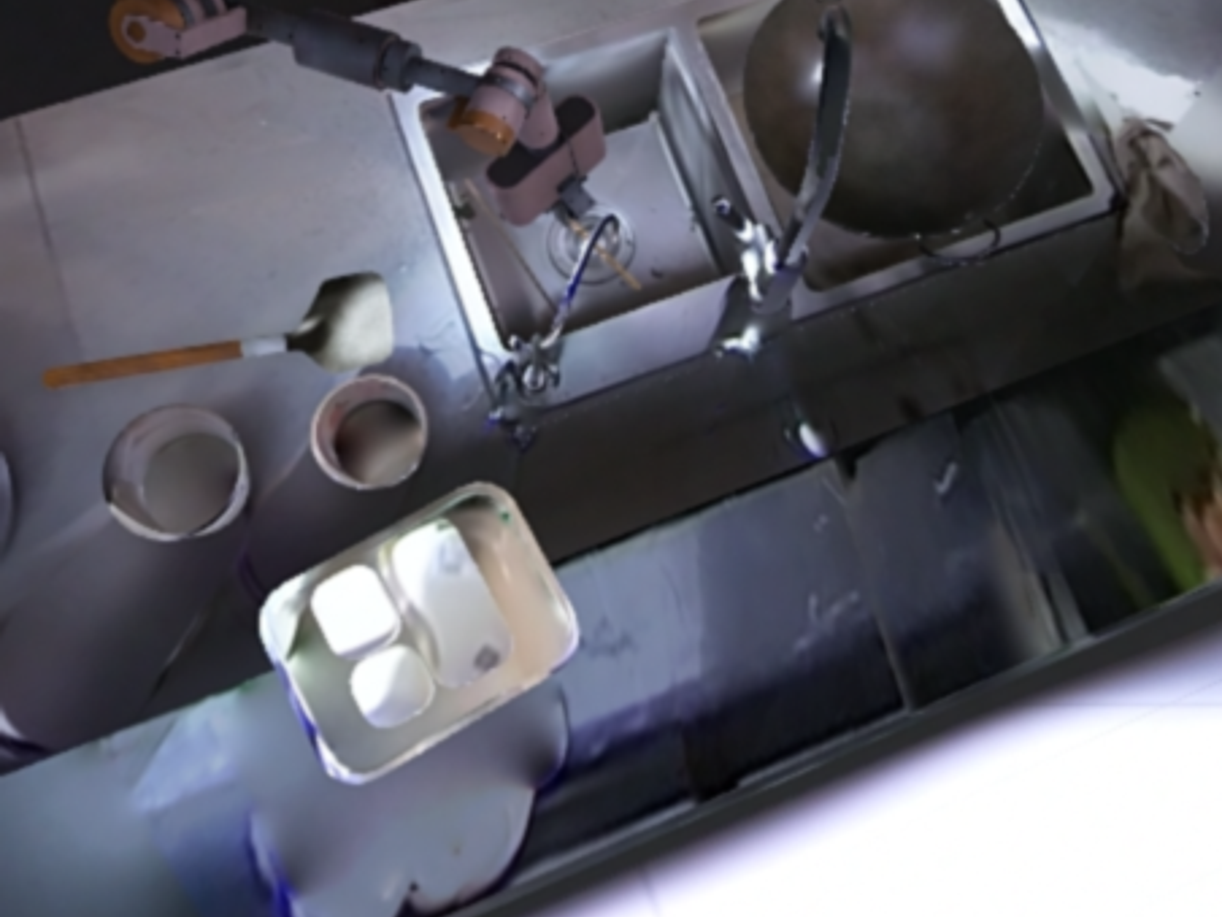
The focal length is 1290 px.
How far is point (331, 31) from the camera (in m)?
1.255
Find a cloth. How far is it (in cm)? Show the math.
Position in the image: (1171, 209)
Opposite edges: (1117, 135), (1205, 238)
Size in pixels = √((1205 − 1117)² + (238 − 135)²) = 135 px
Actual size ≈ 15.4 cm
Depth = focal length × actual size ÷ size in pixels = 1290 × 15.4 ÷ 135 = 147.2 cm
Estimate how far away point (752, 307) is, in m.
1.399
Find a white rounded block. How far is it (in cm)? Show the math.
Position in the image: (360, 593)
Opposite edges: (323, 630), (389, 597)
Size in pixels = √((389 − 323)² + (630 − 597)²) = 74 px
Actual size ≈ 6.1 cm
Depth = focal length × actual size ÷ size in pixels = 1290 × 6.1 ÷ 74 = 106.3 cm
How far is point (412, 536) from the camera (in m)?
1.137
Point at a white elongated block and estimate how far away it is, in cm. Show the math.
Position in the image: (452, 618)
Opposite edges: (409, 530), (482, 676)
Size in pixels = √((482 − 409)² + (676 − 530)²) = 163 px
Actual size ≈ 14.2 cm
Depth = focal length × actual size ÷ size in pixels = 1290 × 14.2 ÷ 163 = 112.4 cm
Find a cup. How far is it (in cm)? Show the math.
Position in the image: (155, 480)
Opposite edges: (102, 472), (248, 472)
Size in pixels = 248 − 102 = 146 px
Actual size ≈ 13.7 cm
Depth = focal length × actual size ÷ size in pixels = 1290 × 13.7 ÷ 146 = 121.0 cm
